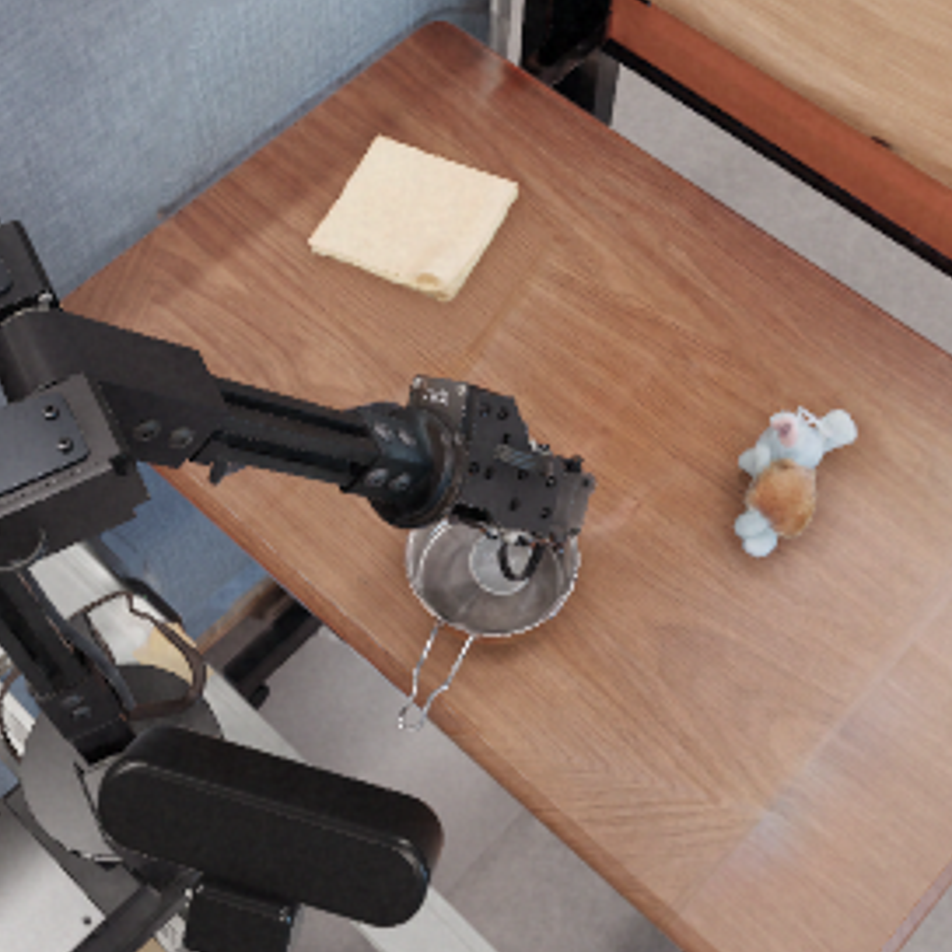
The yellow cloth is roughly 11 cm across.
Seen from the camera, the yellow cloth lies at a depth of 92 cm.
